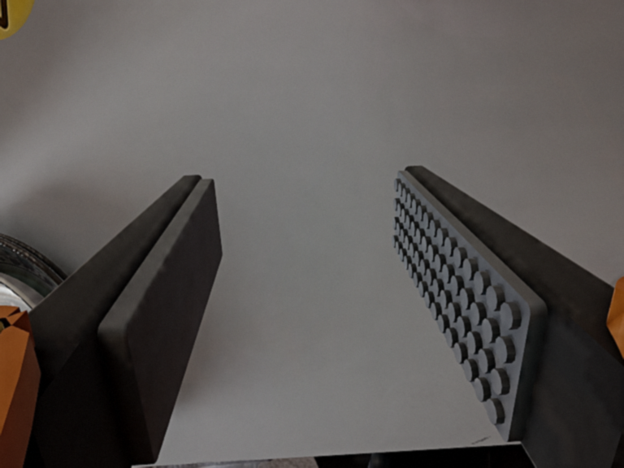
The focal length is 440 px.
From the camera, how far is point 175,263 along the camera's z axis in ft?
0.22

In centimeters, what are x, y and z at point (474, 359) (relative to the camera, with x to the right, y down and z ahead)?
(2.4, 1.8, 6.5)

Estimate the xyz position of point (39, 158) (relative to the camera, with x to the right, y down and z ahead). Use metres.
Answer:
(-0.188, -0.052, 0.306)

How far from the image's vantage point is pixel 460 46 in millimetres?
199

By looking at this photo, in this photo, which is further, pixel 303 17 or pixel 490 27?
pixel 303 17

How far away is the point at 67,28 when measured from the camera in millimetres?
264

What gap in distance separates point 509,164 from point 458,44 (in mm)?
60

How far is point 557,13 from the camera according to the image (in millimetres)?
183

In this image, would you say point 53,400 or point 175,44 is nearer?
point 53,400

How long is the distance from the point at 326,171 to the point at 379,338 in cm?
10.4

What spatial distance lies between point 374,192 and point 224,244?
0.10 m

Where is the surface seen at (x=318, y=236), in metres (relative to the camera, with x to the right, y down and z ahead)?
(0.004, 0.001, 0.254)

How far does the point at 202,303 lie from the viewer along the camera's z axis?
0.282 ft

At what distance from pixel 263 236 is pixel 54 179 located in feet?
0.52

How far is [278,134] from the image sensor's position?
0.24 metres

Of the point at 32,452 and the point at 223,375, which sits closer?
the point at 32,452

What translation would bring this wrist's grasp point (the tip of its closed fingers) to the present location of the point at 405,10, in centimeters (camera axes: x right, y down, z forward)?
(4.4, -9.6, 9.1)

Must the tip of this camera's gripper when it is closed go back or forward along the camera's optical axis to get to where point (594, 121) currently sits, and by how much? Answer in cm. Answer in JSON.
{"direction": "forward", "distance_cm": 8.1}

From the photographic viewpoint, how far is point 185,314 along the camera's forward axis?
0.238 feet

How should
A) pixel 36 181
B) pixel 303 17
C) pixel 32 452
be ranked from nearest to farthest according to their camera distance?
pixel 32 452, pixel 303 17, pixel 36 181

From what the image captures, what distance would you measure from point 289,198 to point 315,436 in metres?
0.17

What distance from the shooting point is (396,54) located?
0.686 feet

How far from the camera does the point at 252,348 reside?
29.8 centimetres

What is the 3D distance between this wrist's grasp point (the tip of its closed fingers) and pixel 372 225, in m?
0.14

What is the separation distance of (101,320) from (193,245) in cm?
3.3

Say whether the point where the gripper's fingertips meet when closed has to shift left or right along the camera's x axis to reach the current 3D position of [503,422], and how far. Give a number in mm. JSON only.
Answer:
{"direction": "right", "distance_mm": 26}

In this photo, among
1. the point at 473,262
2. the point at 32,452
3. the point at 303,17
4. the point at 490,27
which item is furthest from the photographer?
the point at 303,17
